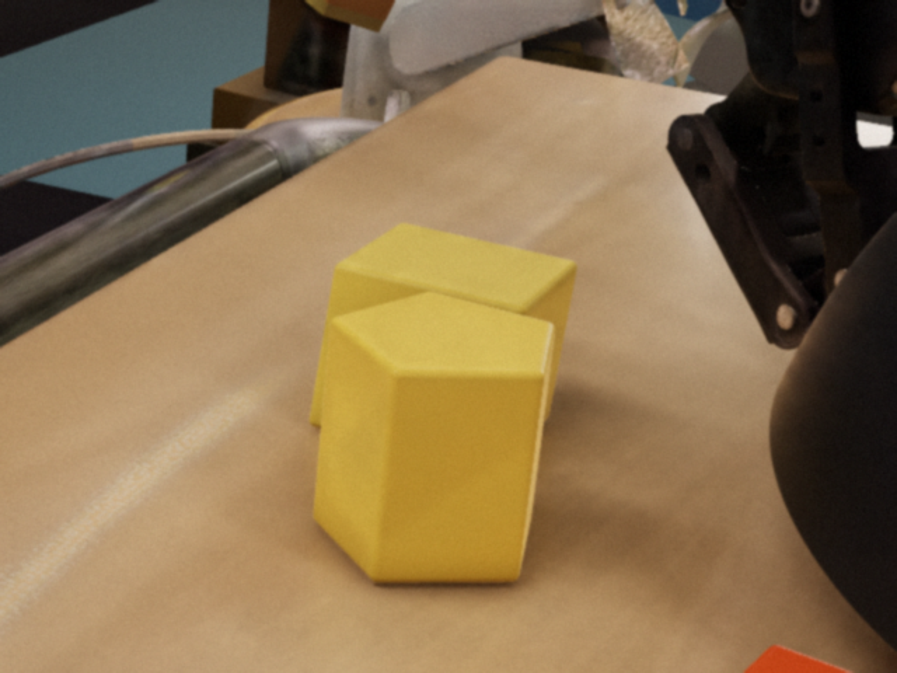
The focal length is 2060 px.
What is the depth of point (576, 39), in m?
0.808
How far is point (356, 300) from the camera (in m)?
0.400
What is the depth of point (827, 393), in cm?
33.9
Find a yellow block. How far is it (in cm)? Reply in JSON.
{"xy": [440, 422], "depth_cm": 33.9}
